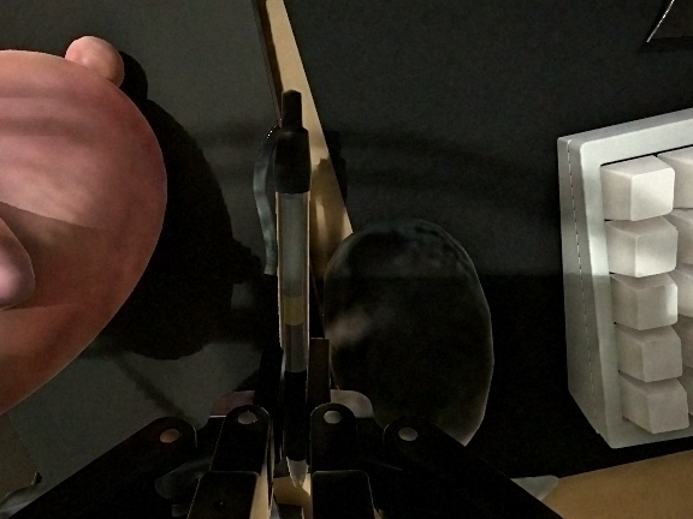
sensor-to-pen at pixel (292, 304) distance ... 146 mm
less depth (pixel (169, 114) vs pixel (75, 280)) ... pixel (75, 280)
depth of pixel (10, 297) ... 74 mm
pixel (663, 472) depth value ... 243 mm
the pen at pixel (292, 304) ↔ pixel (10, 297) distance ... 82 mm
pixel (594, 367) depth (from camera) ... 181 mm
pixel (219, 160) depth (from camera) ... 162 mm
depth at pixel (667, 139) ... 157 mm
